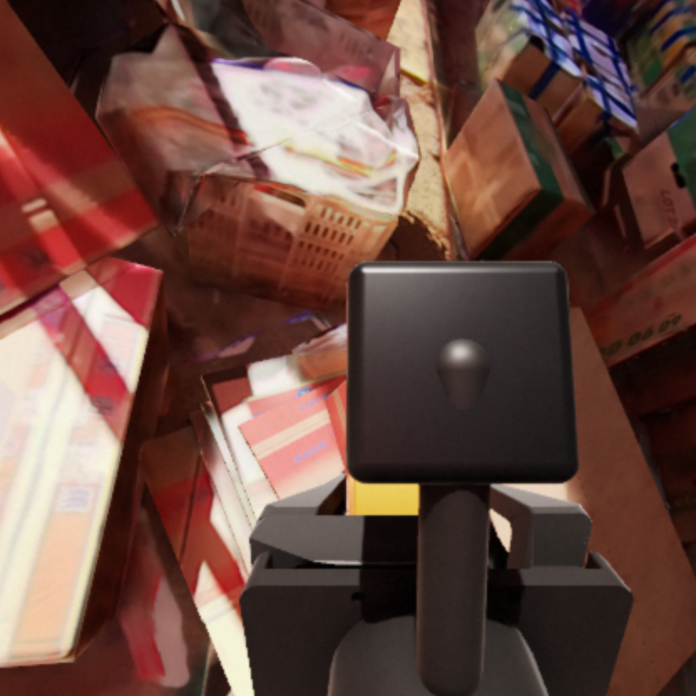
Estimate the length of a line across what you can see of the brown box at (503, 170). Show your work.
Real span ≈ 49.1 cm
Edges: (474, 108), (545, 256)
Apparent span = sqrt((545 - 474)^2 + (256 - 108)^2) = 164 px
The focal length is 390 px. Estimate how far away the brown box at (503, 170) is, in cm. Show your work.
Distance = focal length * real span / apparent span = 390 * 49.1 / 164 = 116.8 cm
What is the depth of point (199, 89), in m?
0.55
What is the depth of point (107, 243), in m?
0.44
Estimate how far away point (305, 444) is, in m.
0.57
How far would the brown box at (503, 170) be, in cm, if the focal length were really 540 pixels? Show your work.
Distance = focal length * real span / apparent span = 540 * 49.1 / 164 = 161.7 cm
